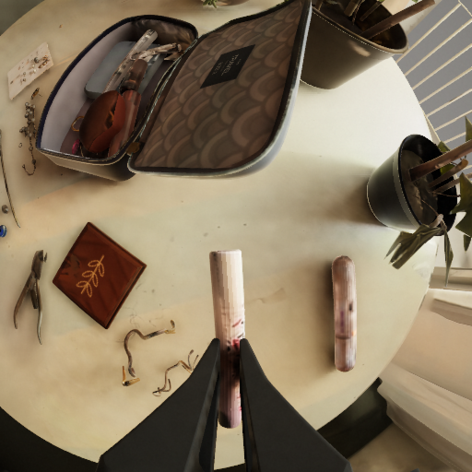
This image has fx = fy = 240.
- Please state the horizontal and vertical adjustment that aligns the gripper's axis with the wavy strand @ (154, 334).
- 64 millimeters left / 55 millimeters down
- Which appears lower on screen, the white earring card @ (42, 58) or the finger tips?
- The finger tips
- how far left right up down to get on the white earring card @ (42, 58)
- 274 millimeters left / 248 millimeters up
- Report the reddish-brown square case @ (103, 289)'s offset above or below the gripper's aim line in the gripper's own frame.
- 32 millimeters down
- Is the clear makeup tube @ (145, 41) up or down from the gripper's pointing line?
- Up
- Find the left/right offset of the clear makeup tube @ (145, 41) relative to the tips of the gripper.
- 100 millimeters left
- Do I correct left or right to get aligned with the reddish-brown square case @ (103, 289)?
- Left
